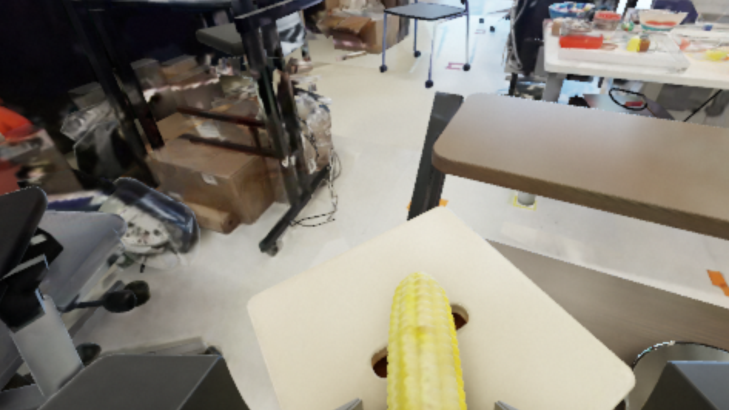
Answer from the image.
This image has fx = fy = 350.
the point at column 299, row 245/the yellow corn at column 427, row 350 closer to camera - The yellow corn at column 427, row 350
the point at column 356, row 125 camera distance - 2032 mm
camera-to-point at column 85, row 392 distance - 50 mm
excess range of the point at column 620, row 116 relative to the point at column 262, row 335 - 115 mm
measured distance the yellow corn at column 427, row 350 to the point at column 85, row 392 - 120 mm
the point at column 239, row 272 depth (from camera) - 1280 mm
